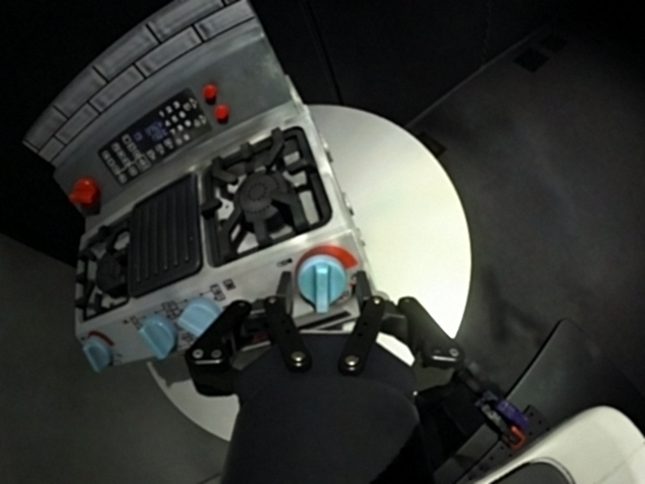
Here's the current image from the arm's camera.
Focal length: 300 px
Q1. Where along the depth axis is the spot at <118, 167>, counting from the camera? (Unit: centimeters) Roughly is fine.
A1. about 31 cm

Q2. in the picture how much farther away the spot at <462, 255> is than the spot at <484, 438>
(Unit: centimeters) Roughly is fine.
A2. about 17 cm

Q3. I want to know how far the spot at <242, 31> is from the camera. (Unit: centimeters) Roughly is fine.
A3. about 25 cm

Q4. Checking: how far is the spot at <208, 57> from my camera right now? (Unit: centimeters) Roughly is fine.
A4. about 26 cm

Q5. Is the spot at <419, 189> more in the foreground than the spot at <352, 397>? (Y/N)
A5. N

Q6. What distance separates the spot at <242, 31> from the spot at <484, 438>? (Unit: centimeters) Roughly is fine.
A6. about 68 cm

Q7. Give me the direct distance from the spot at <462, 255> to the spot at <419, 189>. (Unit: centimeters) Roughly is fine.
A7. about 18 cm

